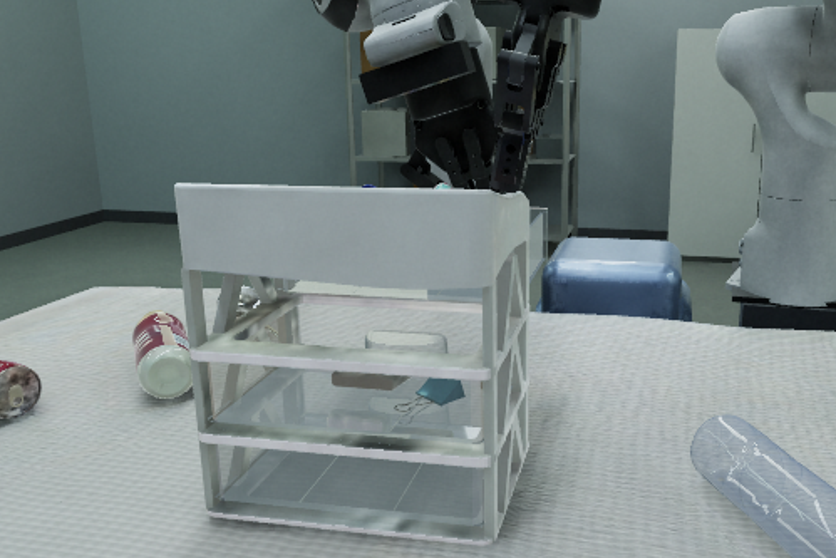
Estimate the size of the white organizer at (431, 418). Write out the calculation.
Physical size ~ 24.0 cm
Edges: (191, 360), (527, 368)
Size in pixels = sqrt((527 - 191)**2 + (368 - 360)**2) = 336 px
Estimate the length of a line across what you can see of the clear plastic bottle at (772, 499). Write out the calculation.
Physical size ~ 5.1 cm
Edges: (754, 522), (801, 464)
Size in pixels = sqrt((801 - 754)**2 + (522 - 464)**2) = 75 px
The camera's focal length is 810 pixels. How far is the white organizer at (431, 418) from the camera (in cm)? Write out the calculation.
Depth = focal length * physical size / size in pixels = 810 * 24.0 / 336 = 57.9 cm
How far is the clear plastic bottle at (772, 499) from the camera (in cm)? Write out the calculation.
Depth = focal length * physical size / size in pixels = 810 * 5.1 / 75 = 55.1 cm
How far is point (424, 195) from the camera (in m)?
0.502
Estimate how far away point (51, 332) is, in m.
0.999
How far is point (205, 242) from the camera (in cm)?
53.6
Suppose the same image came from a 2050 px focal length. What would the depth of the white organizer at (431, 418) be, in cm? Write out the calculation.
Depth = focal length * physical size / size in pixels = 2050 * 24.0 / 336 = 146.4 cm
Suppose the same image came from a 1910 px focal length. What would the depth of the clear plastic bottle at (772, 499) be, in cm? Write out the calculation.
Depth = focal length * physical size / size in pixels = 1910 * 5.1 / 75 = 129.9 cm
